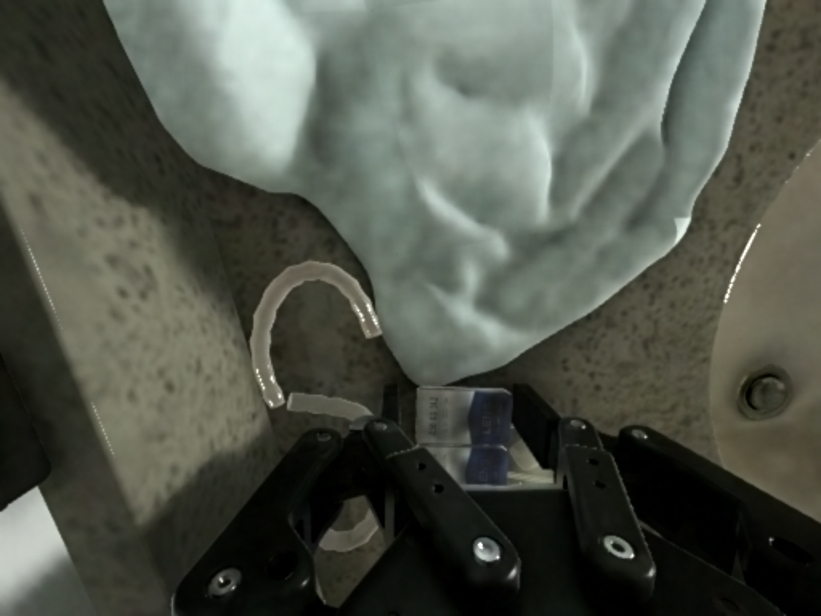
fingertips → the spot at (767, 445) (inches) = 15.7
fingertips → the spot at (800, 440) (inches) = 16.8
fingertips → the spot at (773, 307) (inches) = 15.1
